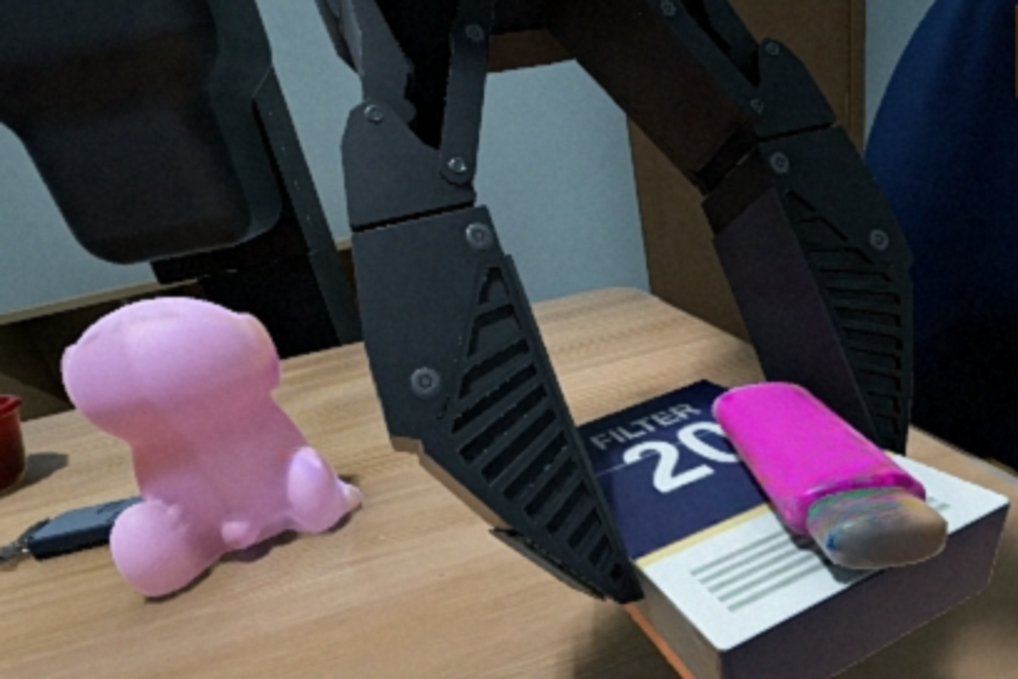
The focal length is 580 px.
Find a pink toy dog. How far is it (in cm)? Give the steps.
Location: (215, 498)
Endpoints: (145, 299), (245, 546)
Span in the image = sqrt((245 - 145)^2 + (546 - 299)^2) = 266 px
Physical span: about 10.8 cm
Distance = focal length * physical span / span in the image = 580 * 10.8 / 266 = 23.5 cm
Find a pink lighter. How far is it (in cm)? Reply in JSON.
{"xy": [852, 478], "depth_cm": 8.8}
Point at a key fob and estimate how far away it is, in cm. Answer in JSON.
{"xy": [86, 522], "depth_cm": 29.8}
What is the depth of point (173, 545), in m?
0.238
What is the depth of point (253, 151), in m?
0.646
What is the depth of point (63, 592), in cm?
26.2
